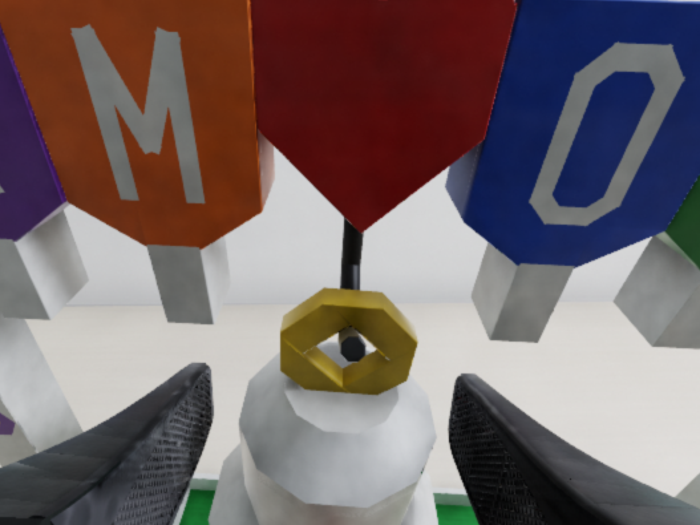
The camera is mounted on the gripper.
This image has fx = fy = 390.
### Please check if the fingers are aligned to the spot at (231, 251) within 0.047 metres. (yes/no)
No

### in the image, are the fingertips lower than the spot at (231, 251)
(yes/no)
Yes

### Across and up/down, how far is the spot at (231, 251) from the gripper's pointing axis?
Left: 0.108 metres, then down: 0.043 metres

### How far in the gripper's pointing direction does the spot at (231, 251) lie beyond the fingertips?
0.312 metres

